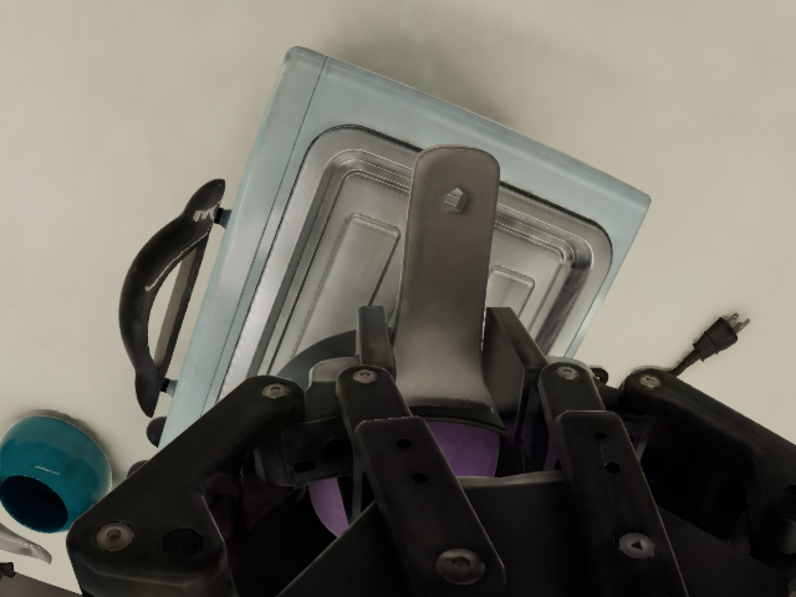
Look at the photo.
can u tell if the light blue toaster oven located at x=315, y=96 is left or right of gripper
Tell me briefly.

Pretty sure it's left.

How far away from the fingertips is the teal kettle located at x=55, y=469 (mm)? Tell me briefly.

446 millimetres in a straight line.

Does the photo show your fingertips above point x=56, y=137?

No.

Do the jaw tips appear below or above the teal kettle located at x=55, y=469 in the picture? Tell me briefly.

The jaw tips appear above the teal kettle located at x=55, y=469 in the picture.

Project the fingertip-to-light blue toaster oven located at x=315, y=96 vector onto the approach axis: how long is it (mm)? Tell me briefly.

Close to 98 millimetres.

